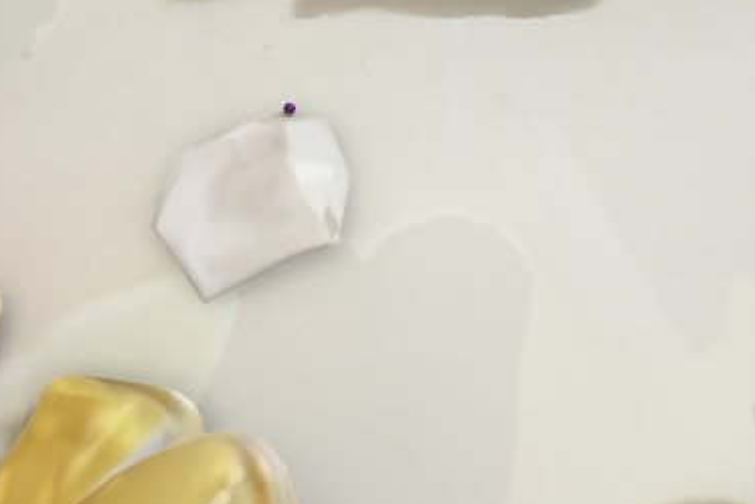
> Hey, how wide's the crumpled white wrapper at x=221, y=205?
69mm.
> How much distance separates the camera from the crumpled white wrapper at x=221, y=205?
458mm.
